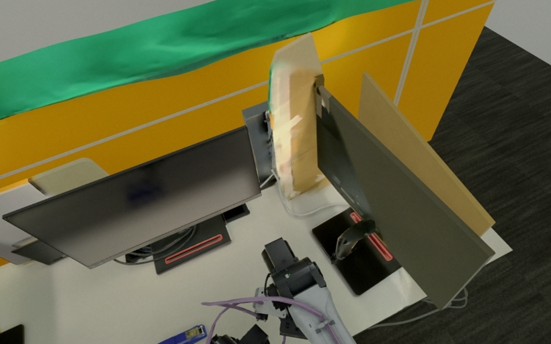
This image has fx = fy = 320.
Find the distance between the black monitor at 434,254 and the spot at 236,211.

0.596 metres

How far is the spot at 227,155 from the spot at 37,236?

0.426 metres

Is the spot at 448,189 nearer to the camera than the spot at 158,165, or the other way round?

the spot at 448,189

